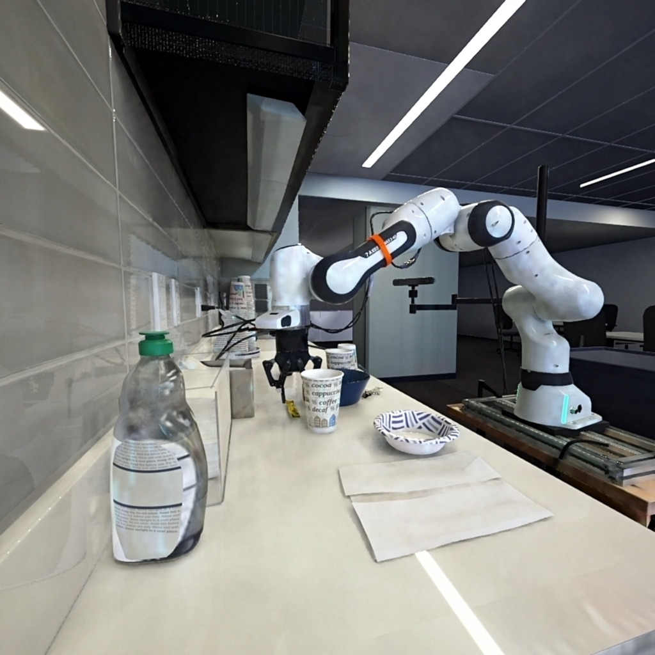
How far off is pixel (198,604) from whoever took this picture?
Options: 26.8 cm | 12.4 cm
-> 26.8 cm
How far is the cup seen at (320,389) to pixel (116,259)?
Options: 68.7 cm | 38.9 cm
-> 38.9 cm
Work out how far the white sheet seen at (430,496) is from pixel (520,249).
Options: 65.7 cm | 140.6 cm
-> 65.7 cm
Taking the white sheet seen at (430,496) as the closer one, how much farther is the cup seen at (320,389)?
Options: 11.8 cm | 19.1 cm | 30.9 cm
-> 19.1 cm
Which of pixel (167,462) and pixel (13,292) is at the greater distance from the camera?
Options: pixel (167,462) | pixel (13,292)
-> pixel (167,462)
Identify the one closer to the camera: pixel (104,580) or pixel (520,249).
Options: pixel (520,249) | pixel (104,580)
-> pixel (104,580)
